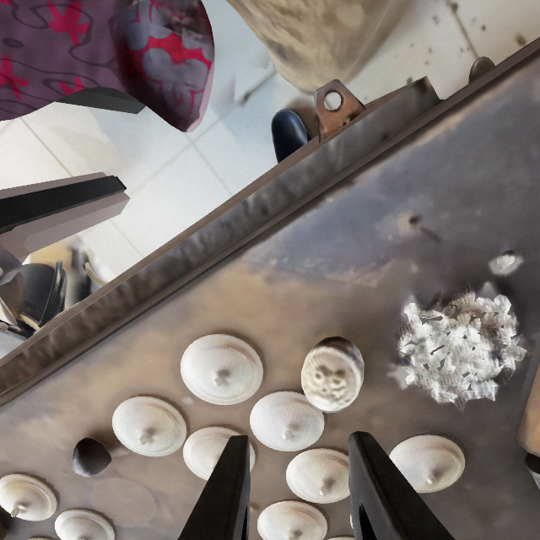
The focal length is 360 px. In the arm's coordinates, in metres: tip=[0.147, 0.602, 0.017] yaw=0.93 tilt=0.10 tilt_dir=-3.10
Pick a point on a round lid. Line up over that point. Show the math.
Round lid: at (213, 359)
Going straight down, the gripper lands at: (297, 373)
Error right in the image ≈ -0.029 m
Error up in the image ≈ 0.007 m
Image right, in the arm's axes = (cos(yaw), sin(yaw)) = (cos(0.93), sin(0.93)) = (0.598, 0.802)
Image up, in the arm's axes = (-sin(yaw), cos(yaw)) = (-0.802, 0.598)
Move = error right · image right + error up · image up = -0.029 · (0.598, 0.802) + 0.007 · (-0.802, 0.598) = (-0.023, -0.019) m
Goal = tip + move = (0.147, 0.602) + (-0.023, -0.019) = (0.124, 0.583) m
Distance to move = √((-0.023)² + (-0.019)²) = 0.030 m
Lined up before the move (within 0.02 m)? 0.030 ≥ 0.02, so no
